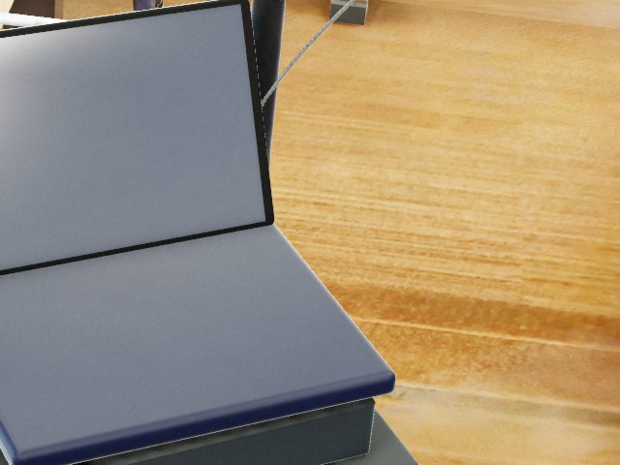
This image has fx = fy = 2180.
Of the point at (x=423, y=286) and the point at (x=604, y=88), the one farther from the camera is the point at (x=604, y=88).
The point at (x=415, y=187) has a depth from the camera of 4.20 metres.
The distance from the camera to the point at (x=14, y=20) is 2.93 metres.
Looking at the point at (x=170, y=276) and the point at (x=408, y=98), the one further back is the point at (x=408, y=98).
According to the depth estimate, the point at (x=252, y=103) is 2.20 metres from the camera.
